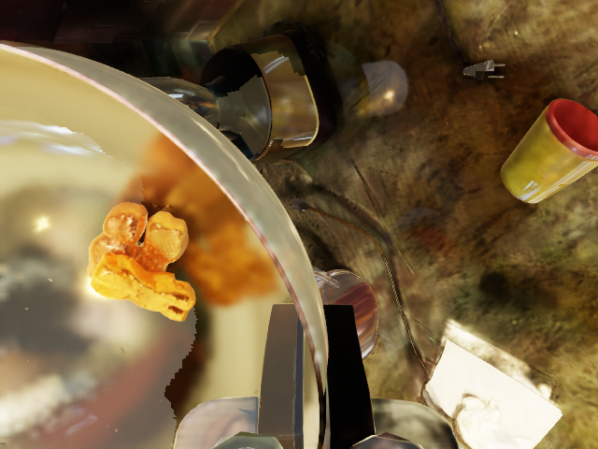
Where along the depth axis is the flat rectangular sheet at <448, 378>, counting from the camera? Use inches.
Approximately 28.2 inches
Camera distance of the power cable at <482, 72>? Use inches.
Approximately 21.7 inches
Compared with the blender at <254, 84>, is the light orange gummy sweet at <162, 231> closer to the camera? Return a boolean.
True
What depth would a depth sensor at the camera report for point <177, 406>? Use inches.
Approximately 5.7 inches
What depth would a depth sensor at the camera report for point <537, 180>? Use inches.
Approximately 19.3 inches
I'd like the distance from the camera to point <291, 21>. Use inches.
Approximately 29.6 inches
